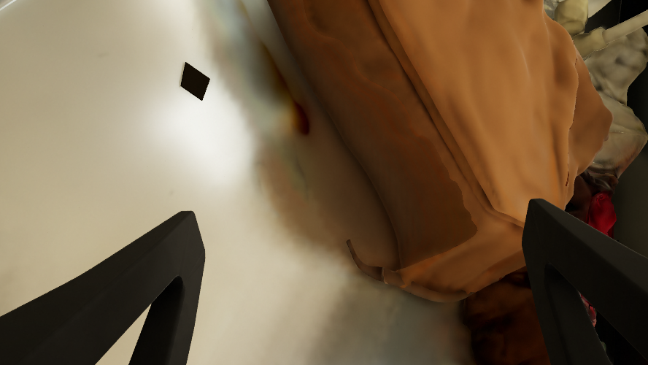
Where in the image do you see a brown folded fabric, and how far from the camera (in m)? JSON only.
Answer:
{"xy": [449, 35], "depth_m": 0.339}

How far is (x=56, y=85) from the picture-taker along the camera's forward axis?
0.271 m

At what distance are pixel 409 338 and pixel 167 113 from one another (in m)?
0.274

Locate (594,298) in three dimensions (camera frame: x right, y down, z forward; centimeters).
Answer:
(4.5, 1.9, 8.2)

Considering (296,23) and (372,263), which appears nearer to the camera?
(296,23)

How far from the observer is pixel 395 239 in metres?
0.445

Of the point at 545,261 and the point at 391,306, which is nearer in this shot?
the point at 545,261

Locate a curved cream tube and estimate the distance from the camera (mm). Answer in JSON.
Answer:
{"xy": [632, 24], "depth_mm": 645}

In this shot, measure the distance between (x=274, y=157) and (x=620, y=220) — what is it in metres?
0.678

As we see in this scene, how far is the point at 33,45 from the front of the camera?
0.266 meters

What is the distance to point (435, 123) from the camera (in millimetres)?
331

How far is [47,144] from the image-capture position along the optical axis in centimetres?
26.5

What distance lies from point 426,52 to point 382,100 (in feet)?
0.141

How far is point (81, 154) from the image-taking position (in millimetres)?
275

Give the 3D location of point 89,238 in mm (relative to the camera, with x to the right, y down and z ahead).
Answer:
(-118, 28, 273)

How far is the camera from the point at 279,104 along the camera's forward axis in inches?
14.65

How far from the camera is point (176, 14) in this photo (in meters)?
0.324

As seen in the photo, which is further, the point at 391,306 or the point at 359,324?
the point at 391,306

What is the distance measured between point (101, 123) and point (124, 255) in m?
0.213

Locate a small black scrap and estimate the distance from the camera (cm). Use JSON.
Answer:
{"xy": [193, 82], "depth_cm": 32.4}
